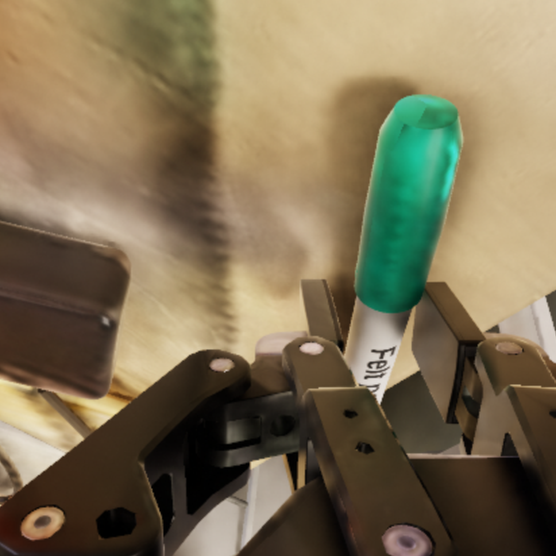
Relative to the camera, pixel (374, 402) sits at a depth of 0.099 meters.
Relative to the camera, the dark charger at (61, 308) sits at a depth of 0.154 meters.
Relative to the camera, pixel (340, 447) sits at a depth of 0.088 meters.
Relative to the camera, pixel (70, 483) sits at a depth of 0.086 meters.
Relative to the camera, pixel (193, 382) sits at a depth of 0.112 meters.
Relative to the camera, pixel (6, 239) sits at a depth of 0.164 meters.
Of pixel (185, 463) and pixel (84, 454), the more remote from the camera is pixel (185, 463).
